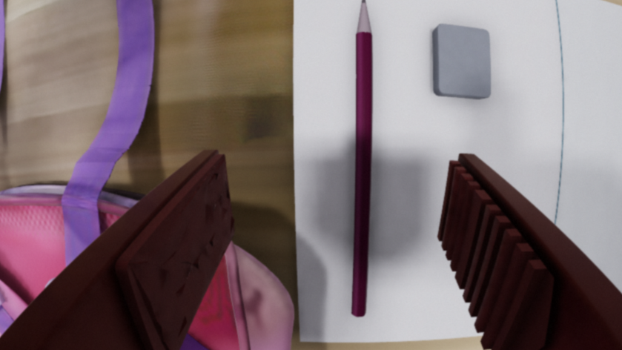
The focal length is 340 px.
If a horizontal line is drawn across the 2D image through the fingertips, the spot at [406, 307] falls below it.
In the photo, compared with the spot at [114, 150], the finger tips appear lower.
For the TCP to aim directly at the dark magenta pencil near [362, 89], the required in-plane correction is 1.1cm to the right and 1.3cm up.
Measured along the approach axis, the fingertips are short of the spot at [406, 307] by 6.8cm.
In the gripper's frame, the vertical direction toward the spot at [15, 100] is up.
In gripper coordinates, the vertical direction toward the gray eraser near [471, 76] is up.
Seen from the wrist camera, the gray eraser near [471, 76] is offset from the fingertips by 6.3cm to the right.
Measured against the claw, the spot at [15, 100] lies left.
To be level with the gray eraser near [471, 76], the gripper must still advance 8.9cm.
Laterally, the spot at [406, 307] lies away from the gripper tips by 4.0cm to the right.
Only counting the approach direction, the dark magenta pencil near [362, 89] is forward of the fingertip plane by 9.1cm.
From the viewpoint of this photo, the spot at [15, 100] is 16.8cm away.
